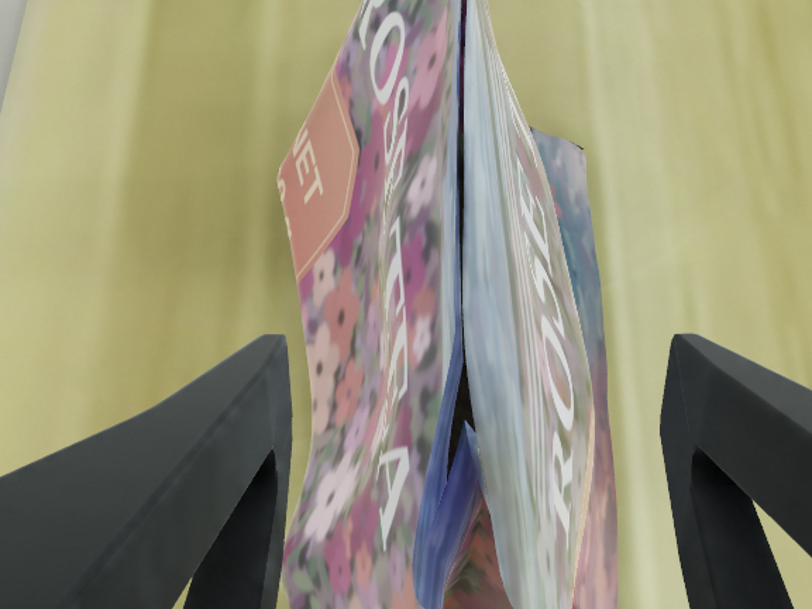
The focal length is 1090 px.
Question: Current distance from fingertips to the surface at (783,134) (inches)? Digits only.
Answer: 8.4

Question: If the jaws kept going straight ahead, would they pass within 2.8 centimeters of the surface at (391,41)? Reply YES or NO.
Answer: YES

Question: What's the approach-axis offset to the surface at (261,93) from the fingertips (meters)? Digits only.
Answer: 0.211

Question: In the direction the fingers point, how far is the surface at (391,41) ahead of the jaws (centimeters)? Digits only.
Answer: 10.2

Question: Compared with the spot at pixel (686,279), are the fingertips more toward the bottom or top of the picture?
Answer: bottom

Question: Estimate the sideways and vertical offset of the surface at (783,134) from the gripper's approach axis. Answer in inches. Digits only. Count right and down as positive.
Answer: 3.8, 1.8

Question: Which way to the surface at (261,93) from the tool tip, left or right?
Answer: left

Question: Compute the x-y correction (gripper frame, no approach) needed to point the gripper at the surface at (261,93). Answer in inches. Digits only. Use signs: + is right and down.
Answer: -2.2, 1.7

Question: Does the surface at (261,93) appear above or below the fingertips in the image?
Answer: above

